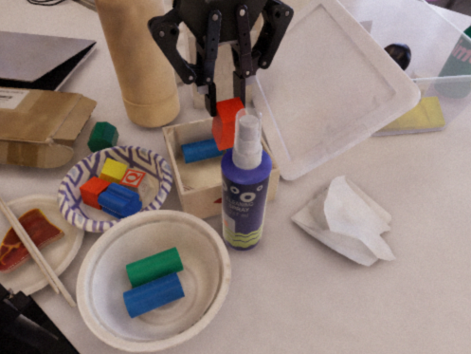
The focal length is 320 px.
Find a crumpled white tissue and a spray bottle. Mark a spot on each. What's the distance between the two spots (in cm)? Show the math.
Crumpled white tissue: pixel (332, 213), depth ≈ 40.0 cm
Spray bottle: pixel (249, 189), depth ≈ 30.5 cm
Offset in the image plane ≈ 11.3 cm
Depth offset = 40.0 − 30.5 = 9.5 cm
Distance = √(offset in the image plane² + depth offset²) = √(11.3² + 9.5²) = 14.8 cm
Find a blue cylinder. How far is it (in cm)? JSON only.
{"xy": [210, 147], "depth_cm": 47.8}
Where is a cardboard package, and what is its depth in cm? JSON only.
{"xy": [16, 121], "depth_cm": 49.0}
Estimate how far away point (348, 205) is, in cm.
41.4
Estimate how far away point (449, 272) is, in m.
0.39
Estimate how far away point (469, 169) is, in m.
0.49
